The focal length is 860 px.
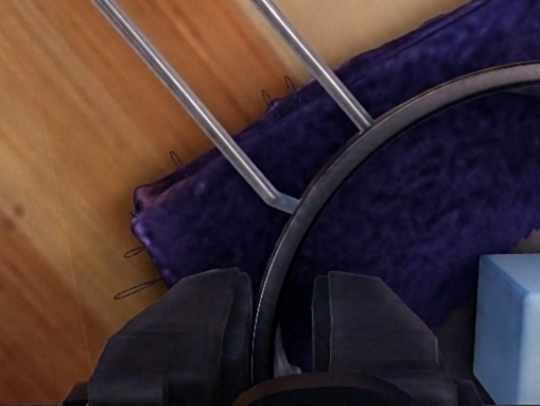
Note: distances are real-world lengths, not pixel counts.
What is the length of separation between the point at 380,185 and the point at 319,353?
1.82 inches

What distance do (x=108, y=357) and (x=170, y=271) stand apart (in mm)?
47

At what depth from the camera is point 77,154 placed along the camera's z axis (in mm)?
167

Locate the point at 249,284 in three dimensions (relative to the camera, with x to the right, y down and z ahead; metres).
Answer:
(-0.003, 0.014, 0.146)

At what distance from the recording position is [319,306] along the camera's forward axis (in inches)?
5.25

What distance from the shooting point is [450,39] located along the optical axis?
5.99 inches

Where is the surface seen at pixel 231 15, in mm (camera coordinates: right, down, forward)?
(-7, -36, 164)

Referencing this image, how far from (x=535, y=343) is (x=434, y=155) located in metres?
0.038

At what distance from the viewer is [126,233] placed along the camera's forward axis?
17.2cm

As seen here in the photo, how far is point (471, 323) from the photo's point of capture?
6.53 inches

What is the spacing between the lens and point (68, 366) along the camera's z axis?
17.7 centimetres

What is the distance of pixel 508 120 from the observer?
15.6cm

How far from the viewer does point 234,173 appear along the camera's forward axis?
0.154 meters

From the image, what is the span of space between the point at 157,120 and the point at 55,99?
19 millimetres

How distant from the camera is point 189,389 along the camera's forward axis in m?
0.106

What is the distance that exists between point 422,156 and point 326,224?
0.022 meters

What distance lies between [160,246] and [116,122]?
27 millimetres

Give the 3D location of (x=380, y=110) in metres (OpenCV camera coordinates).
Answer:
(0.020, -0.017, 0.154)
